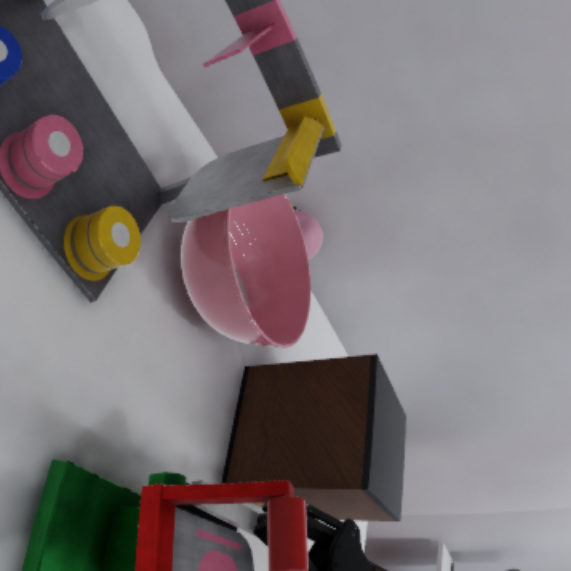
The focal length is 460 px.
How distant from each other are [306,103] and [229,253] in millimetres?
112

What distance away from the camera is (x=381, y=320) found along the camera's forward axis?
0.68 metres

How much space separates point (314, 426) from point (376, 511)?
0.11 m

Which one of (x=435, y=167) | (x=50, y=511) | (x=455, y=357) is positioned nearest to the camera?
(x=50, y=511)

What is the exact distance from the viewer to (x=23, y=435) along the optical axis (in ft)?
0.69

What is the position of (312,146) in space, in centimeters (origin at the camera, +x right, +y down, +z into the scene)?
(1.5, -7.8, 24.8)

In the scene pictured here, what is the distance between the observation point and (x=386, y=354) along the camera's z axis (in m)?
0.75

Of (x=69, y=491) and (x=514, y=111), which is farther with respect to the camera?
(x=514, y=111)

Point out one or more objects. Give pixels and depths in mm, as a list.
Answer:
- plate (234, 173): 266 mm
- pink bowl (256, 255): 447 mm
- yellow tin (95, 251): 254 mm

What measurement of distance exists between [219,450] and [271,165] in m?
0.26

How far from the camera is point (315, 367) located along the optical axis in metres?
0.41

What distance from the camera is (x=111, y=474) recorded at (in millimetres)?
263

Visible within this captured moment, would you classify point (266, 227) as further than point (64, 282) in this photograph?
Yes

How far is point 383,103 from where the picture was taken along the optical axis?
41.6cm

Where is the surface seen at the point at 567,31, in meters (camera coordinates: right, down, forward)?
(0.248, -0.236, 0.313)

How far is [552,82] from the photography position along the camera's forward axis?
35.5cm

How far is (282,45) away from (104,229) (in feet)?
0.50

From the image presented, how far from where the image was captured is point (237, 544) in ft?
0.79
